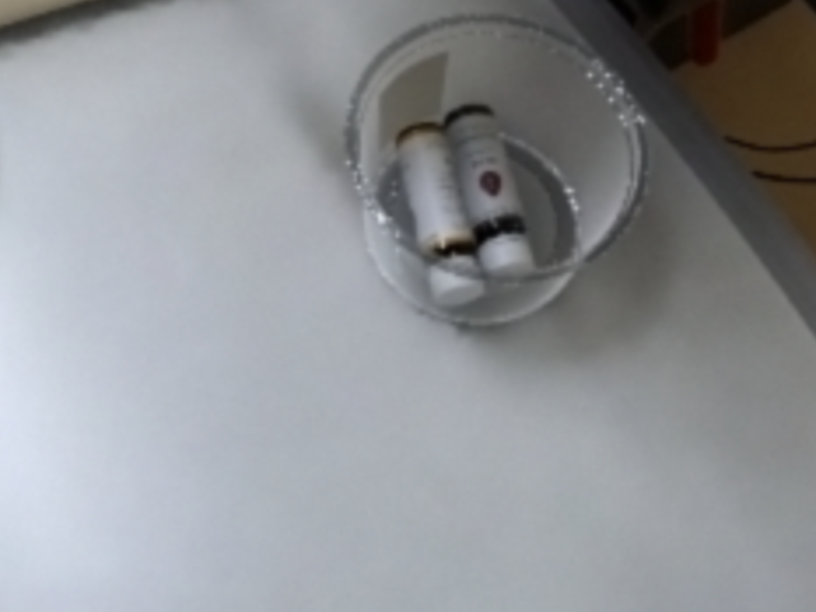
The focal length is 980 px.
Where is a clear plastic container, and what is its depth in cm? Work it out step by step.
Position in the image: (551, 96)
Opposite edges: (463, 14), (537, 307)
Size in the image = sqrt((537 - 463)^2 + (307 - 14)^2) = 302 px
True size: about 12.2 cm
Distance from the camera = focal length * true size / size in the image = 980 * 12.2 / 302 = 39.6 cm
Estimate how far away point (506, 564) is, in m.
0.36
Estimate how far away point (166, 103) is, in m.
0.46
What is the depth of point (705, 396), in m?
0.39
